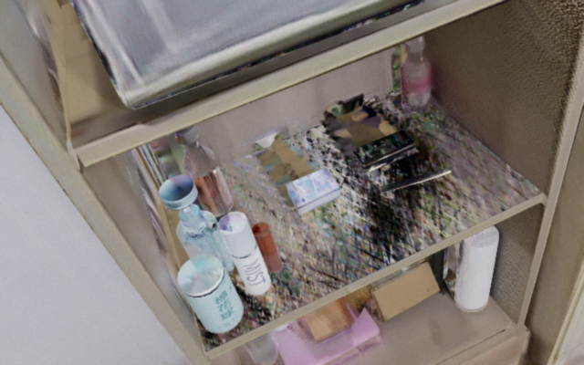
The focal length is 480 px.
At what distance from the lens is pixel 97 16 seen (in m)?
0.285

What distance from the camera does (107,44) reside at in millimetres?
296

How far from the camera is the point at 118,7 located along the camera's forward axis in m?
0.286

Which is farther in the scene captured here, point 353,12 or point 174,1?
point 353,12

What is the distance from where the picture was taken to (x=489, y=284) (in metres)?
0.784

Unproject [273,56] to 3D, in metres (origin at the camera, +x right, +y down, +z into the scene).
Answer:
(-0.014, -0.091, 0.345)

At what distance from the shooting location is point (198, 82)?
335 mm

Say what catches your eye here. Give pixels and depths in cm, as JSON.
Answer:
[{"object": "white spray bottle", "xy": [241, 232], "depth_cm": 48.7}, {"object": "small blue box", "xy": [323, 185], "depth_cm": 64.6}, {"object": "clear pink bottle", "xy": [421, 84], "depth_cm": 71.6}, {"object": "pale blue jar", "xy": [205, 287], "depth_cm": 48.0}]

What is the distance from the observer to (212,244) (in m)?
0.549

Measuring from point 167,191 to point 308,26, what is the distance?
0.251 m

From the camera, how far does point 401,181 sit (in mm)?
633

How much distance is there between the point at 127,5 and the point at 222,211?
406 millimetres

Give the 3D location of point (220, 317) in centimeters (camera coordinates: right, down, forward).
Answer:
(-7.7, 14.5, 51.3)

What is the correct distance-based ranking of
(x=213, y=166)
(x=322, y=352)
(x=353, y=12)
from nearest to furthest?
(x=353, y=12) → (x=213, y=166) → (x=322, y=352)

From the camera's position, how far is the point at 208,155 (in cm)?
61.4

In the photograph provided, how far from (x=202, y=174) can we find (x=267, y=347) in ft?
1.129

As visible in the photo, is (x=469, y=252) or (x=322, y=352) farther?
(x=322, y=352)

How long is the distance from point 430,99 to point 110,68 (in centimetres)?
55.6
